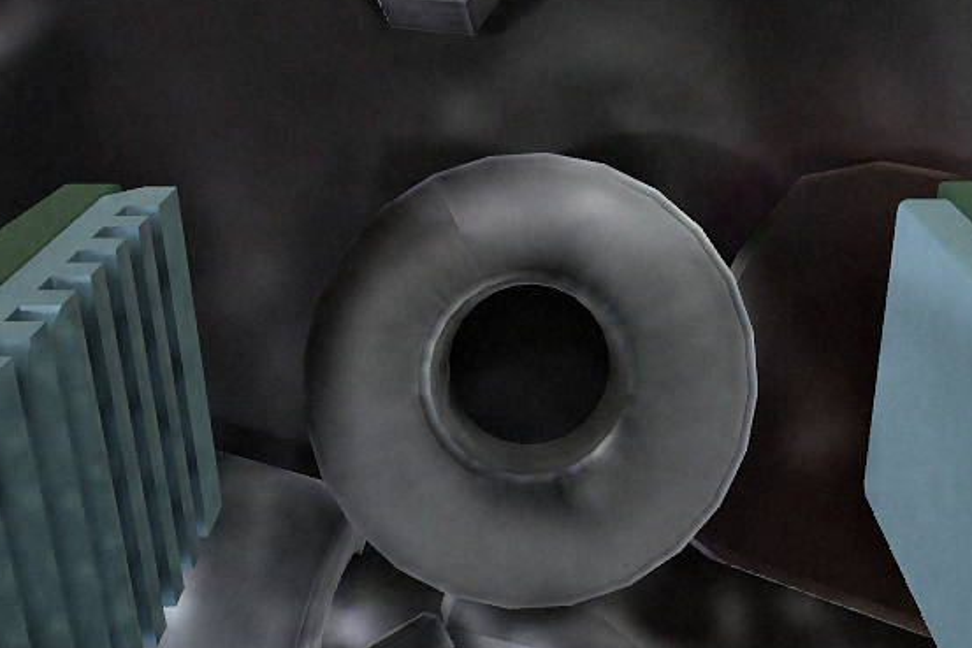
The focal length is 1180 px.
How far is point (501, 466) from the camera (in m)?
0.088
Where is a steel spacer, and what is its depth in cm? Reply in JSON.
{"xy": [640, 478], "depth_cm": 8.4}
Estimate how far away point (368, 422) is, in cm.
8.5
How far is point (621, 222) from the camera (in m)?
0.086
